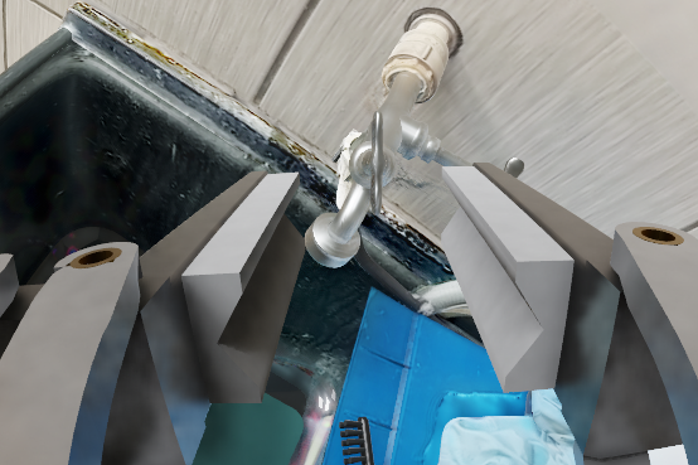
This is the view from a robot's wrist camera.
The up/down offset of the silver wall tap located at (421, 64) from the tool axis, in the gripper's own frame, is 37mm up.
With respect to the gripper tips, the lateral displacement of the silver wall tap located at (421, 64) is 31mm to the right.
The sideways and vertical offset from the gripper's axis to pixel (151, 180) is 216mm to the left and 62mm down.
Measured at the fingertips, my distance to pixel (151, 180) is 426mm.
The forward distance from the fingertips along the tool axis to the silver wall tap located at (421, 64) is 177mm.
